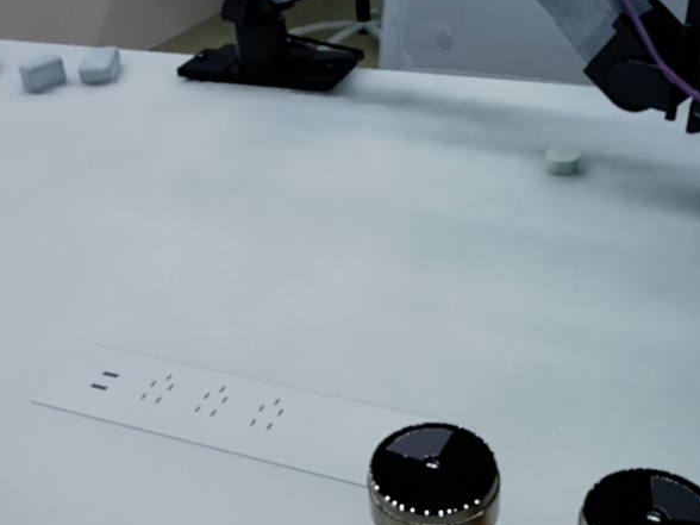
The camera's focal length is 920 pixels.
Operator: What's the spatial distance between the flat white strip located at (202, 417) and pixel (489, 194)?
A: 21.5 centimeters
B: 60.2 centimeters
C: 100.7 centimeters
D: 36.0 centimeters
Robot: D
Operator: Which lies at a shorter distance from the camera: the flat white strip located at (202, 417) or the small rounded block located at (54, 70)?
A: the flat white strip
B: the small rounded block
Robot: A
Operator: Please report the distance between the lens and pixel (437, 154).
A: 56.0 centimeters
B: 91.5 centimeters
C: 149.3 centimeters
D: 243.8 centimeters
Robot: B
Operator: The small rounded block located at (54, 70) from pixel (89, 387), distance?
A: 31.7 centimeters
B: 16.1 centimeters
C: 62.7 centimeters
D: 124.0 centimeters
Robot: C
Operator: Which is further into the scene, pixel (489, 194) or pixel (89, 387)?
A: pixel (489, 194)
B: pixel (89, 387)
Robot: A
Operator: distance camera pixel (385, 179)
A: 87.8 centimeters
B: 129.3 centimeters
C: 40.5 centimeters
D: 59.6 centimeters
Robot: A
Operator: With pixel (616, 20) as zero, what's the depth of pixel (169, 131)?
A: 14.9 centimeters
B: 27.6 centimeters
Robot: B
